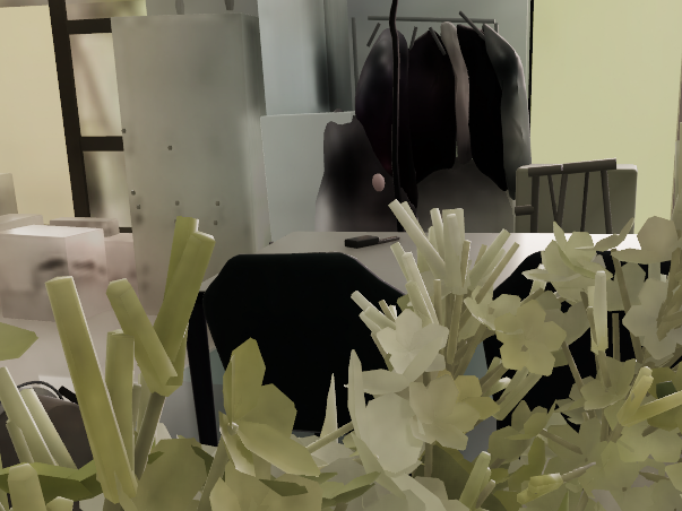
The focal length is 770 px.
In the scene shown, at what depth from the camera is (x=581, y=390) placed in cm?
9.0

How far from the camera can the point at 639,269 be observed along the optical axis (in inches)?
3.64

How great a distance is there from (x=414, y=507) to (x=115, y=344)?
0.04 metres

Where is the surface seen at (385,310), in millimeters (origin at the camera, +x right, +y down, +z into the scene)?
(6, 7, 101)

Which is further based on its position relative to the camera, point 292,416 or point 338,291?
point 338,291

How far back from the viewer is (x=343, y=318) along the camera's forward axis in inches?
58.80

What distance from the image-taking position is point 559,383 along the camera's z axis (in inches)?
56.72

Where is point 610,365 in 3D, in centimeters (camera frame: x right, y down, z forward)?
(3.2, 1.3, 9.0)

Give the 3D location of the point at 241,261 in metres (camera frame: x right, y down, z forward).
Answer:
(-0.190, 0.014, 1.507)

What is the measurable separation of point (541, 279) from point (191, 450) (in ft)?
0.19

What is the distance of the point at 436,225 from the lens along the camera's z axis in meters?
0.10

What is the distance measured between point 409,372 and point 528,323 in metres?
0.02

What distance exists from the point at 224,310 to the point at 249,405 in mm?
1560

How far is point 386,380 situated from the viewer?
8.1 cm

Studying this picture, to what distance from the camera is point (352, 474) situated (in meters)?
0.07

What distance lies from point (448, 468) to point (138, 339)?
0.175ft

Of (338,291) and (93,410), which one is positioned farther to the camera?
(338,291)

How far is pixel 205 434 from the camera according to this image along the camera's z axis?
170.1 cm

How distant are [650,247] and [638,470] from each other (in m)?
0.03

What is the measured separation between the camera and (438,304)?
0.301 feet
